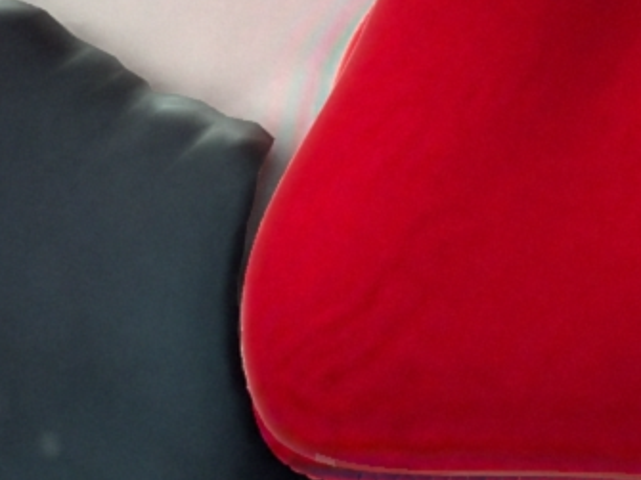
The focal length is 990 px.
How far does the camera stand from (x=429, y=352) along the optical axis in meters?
0.158

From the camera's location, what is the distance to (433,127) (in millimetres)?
171

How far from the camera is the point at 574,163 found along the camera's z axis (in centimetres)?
16.3

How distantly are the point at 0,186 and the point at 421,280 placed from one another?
0.095 m

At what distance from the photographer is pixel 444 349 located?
158mm

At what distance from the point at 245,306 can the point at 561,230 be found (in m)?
0.053

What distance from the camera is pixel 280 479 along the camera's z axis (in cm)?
18.1

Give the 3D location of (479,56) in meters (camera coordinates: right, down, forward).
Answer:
(0.028, -0.032, 0.176)

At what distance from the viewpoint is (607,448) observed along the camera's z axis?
16.6 cm

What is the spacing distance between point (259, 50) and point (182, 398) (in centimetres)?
9.9

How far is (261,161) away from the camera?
0.214 m

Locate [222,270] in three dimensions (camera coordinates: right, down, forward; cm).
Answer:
(-1.9, 0.6, 19.6)

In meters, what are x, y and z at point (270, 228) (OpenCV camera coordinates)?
(-0.009, -0.002, 0.169)

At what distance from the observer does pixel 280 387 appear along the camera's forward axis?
15.9 centimetres

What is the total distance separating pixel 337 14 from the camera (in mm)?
258
